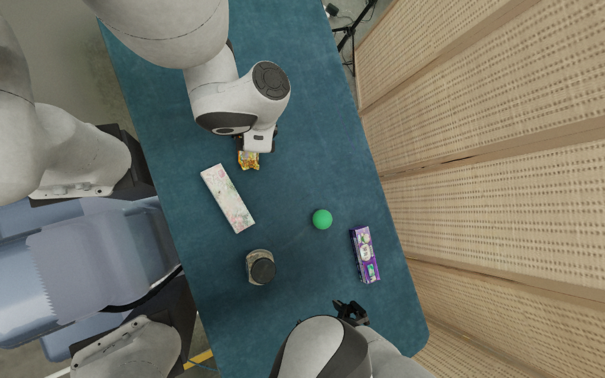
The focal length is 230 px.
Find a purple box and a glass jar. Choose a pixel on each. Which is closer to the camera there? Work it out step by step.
Purple box: pixel (365, 263), depth ~ 77.8 cm
Glass jar: pixel (263, 253), depth ~ 64.6 cm
Comparison: 64.6 < 77.8
Closer: glass jar
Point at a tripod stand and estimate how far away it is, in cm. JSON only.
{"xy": [348, 32], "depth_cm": 128.3}
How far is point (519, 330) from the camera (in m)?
0.926
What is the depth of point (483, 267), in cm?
94.7
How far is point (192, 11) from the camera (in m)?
0.171
